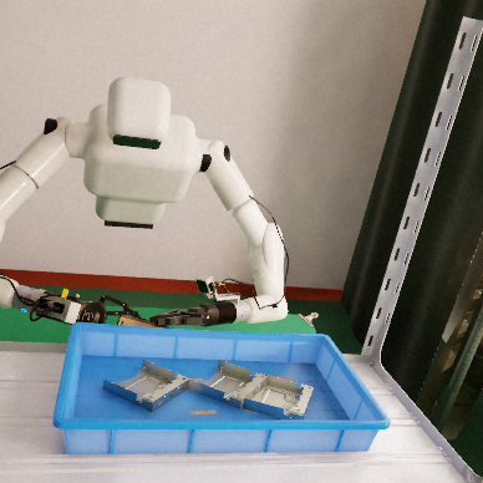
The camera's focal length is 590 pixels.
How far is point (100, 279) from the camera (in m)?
3.272
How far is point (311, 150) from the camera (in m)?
3.210
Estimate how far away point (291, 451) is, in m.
1.010
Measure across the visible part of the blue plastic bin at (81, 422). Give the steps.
Physical size: about 56.3 cm
Edges: (58, 388), (366, 388)
Apparent size = 366 - 58 = 308 px
